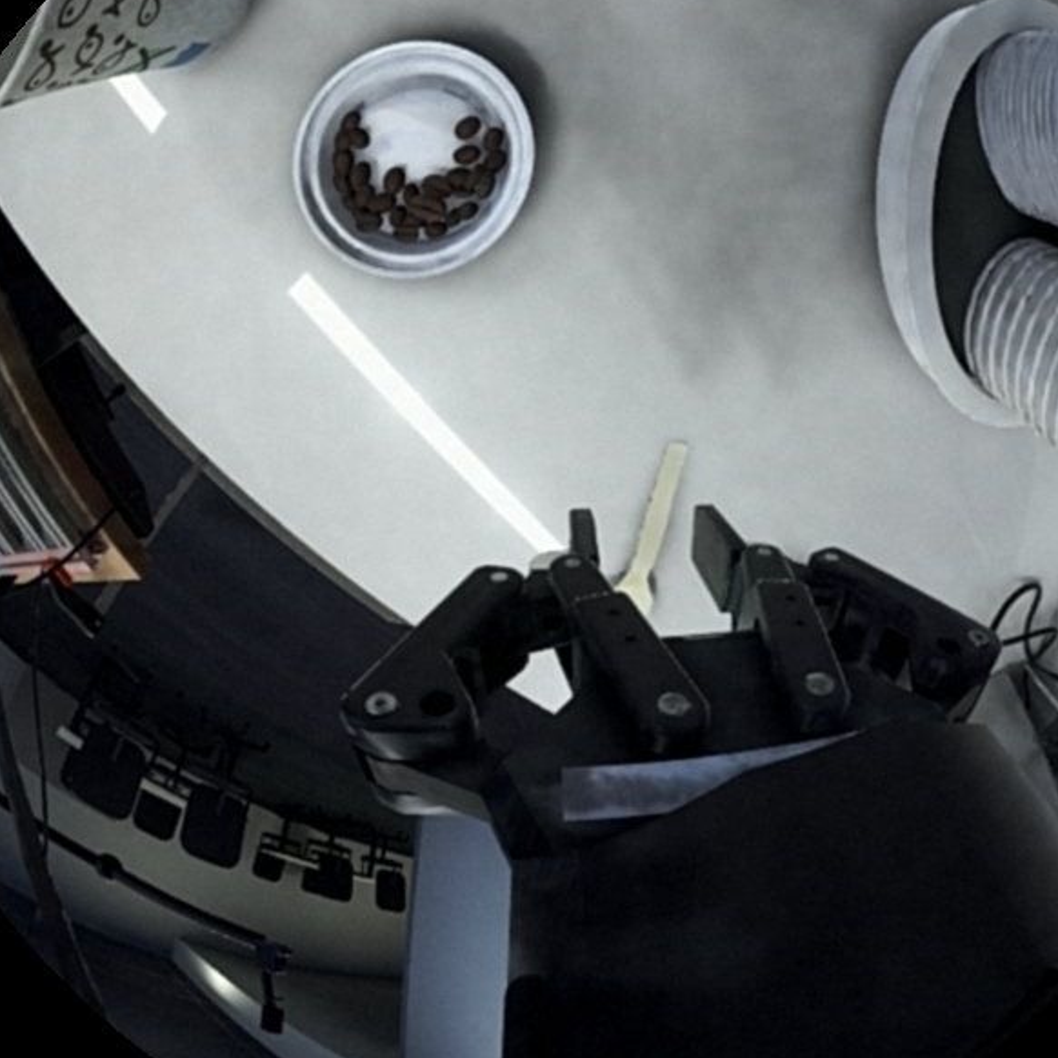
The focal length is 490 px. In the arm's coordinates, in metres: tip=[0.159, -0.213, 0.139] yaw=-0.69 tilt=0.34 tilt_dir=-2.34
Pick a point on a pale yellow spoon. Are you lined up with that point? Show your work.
Pale yellow spoon: at (637, 575)
Where the gripper would land: (619, 410)
Offset right in the image ~ 0.017 m
Offset up in the image ~ -0.112 m
Image right, in the arm's axes = (cos(yaw), sin(yaw)) = (cos(-0.69), sin(-0.69)) = (0.771, -0.637)
Image up, in the arm's axes = (-sin(yaw), cos(yaw)) = (0.637, 0.771)
Move = offset right * image right + offset up * image up = 0.017 * (0.771, -0.637) + (-0.112) * (0.637, 0.771) = (-0.058, -0.097) m
New position = tip + move = (0.159, -0.213) + (-0.058, -0.097) = (0.101, -0.310) m
Length of the move = sqrt((-0.058)**2 + (-0.097)**2) = 0.113 m
Lined up (within 0.02 m)? 0.113 >= 0.02, so no
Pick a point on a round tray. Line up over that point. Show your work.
Round tray: at (926, 269)
Where the gripper would land: (619, 410)
Offset right in the image ~ 0.122 m
Offset up in the image ~ 0.091 m
Image right, in the arm's axes = (cos(yaw), sin(yaw)) = (cos(-0.69), sin(-0.69)) = (0.771, -0.637)
Image up, in the arm's axes = (-sin(yaw), cos(yaw)) = (0.637, 0.771)
Move = offset right * image right + offset up * image up = 0.122 * (0.771, -0.637) + 0.091 * (0.637, 0.771) = (0.152, -0.008) m
New position = tip + move = (0.159, -0.213) + (0.152, -0.008) = (0.311, -0.221) m
Length of the move = sqrt(0.152**2 + (-0.008)**2) = 0.152 m
Lined up already (within 0.02 m)? 0.152 >= 0.02, so no
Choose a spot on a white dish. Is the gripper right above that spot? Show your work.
White dish: at (408, 91)
Where the gripper would land: (619, 410)
Offset right in the image ~ -0.085 m
Offset up in the image ~ 0.149 m
Image right, in the arm's axes = (cos(yaw), sin(yaw)) = (cos(-0.69), sin(-0.69)) = (0.771, -0.637)
Image up, in the arm's axes = (-sin(yaw), cos(yaw)) = (0.637, 0.771)
Move = offset right * image right + offset up * image up = -0.085 * (0.771, -0.637) + 0.149 * (0.637, 0.771) = (0.029, 0.169) m
New position = tip + move = (0.159, -0.213) + (0.029, 0.169) = (0.188, -0.044) m
Length of the move = sqrt(0.029**2 + 0.169**2) = 0.171 m
Lined up (within 0.02 m)? 0.171 >= 0.02, so no
